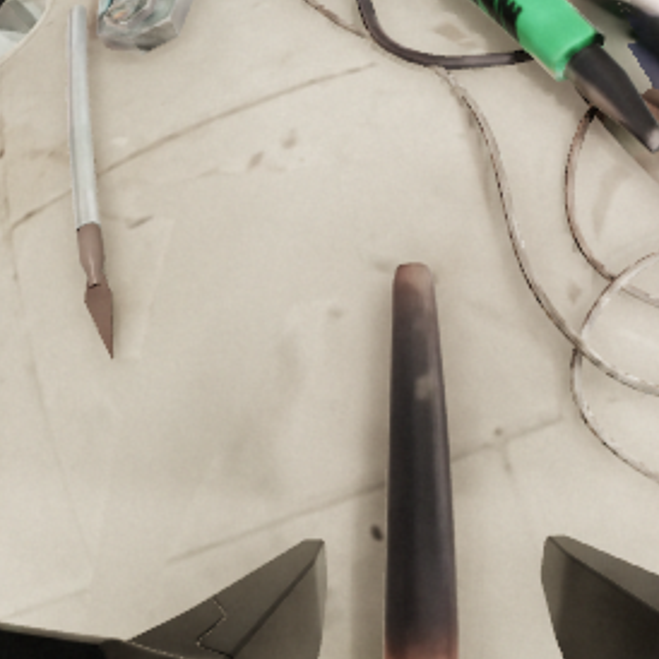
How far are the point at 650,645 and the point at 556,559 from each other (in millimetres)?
34

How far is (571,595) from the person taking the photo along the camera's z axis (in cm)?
7.7

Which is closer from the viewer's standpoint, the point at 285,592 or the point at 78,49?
the point at 285,592

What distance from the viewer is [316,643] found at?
0.08m

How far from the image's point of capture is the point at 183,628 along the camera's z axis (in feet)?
0.19

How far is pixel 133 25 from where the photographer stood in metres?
0.16

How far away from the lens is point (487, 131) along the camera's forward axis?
139 millimetres

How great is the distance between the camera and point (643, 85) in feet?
0.41

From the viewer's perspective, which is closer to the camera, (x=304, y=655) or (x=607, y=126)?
(x=304, y=655)

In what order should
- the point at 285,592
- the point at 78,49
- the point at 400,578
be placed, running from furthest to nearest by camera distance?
the point at 78,49, the point at 400,578, the point at 285,592

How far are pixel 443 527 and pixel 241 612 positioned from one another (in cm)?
5.7

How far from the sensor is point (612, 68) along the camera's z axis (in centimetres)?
12.1

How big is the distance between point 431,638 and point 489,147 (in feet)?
0.41

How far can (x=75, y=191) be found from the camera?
0.15m

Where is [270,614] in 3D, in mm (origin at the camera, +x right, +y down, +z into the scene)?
(-8, 37, 63)

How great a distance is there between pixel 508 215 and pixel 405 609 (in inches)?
3.89

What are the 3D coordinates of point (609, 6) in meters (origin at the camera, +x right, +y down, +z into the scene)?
(0.079, -0.105, 0.129)
